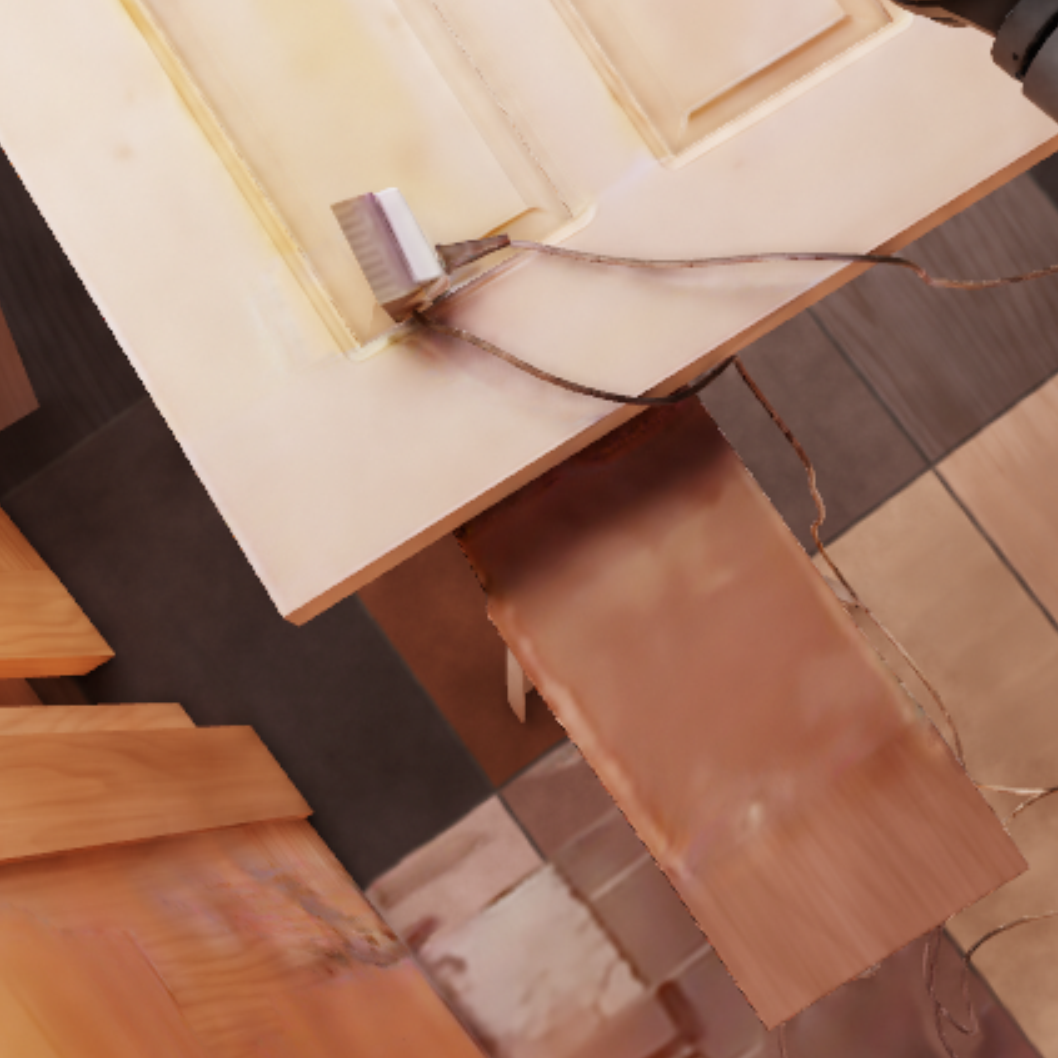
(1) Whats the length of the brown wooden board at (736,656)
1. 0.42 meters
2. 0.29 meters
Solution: 1.
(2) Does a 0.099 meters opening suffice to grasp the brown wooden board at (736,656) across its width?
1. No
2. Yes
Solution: 1.
